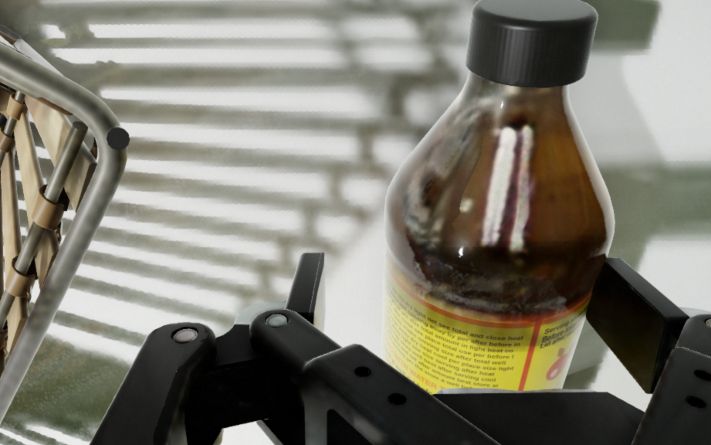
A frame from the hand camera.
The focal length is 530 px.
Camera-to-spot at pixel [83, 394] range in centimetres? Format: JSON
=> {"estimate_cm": 26.5}
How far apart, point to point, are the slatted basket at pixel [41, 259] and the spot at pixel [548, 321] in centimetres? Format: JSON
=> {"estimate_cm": 12.7}
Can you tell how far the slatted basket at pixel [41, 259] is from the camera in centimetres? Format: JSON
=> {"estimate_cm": 10.2}
